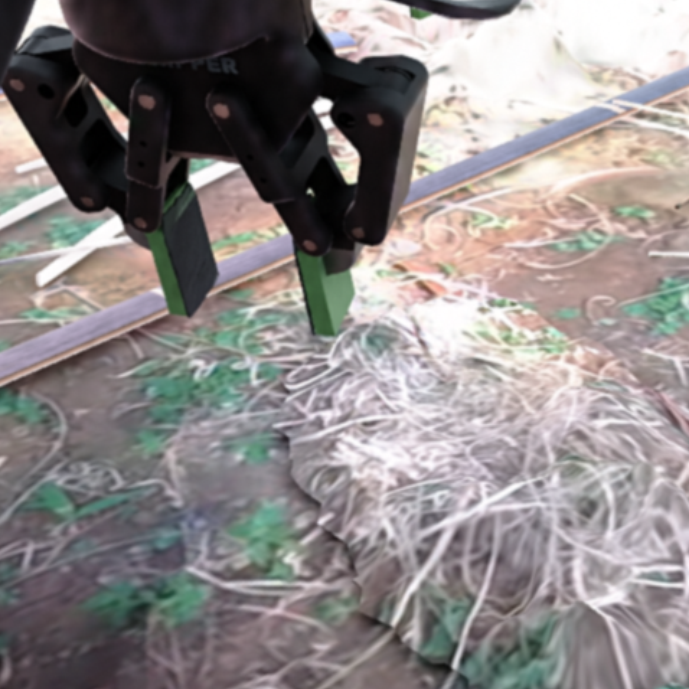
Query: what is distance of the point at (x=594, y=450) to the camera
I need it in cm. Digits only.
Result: 80.7
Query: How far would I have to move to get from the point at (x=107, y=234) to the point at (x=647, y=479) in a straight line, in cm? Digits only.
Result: 49.4
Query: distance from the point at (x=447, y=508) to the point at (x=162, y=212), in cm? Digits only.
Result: 27.7
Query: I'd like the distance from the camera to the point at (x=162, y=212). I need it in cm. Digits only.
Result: 55.2
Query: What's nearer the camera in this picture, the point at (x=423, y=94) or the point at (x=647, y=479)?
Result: point at (x=423, y=94)
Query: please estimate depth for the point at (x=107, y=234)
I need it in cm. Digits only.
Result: 112.2
